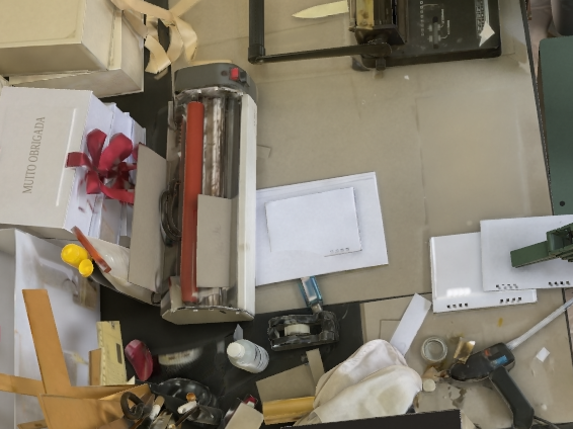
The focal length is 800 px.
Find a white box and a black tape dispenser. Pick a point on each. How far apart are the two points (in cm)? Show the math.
White box: at (33, 146), depth ~ 114.2 cm
Black tape dispenser: at (323, 330), depth ~ 119.6 cm
Difference across the image ~ 48.9 cm
Depth difference = 119.6 - 114.2 = 5.4 cm
Straight-line distance = sqrt(difference across the image**2 + depth difference**2) = sqrt(48.9**2 + 5.4**2) = 49.2 cm
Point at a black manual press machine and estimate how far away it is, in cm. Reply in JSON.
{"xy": [454, 27], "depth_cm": 127.2}
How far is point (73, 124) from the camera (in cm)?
114.0
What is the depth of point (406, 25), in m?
1.280
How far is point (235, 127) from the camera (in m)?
1.256
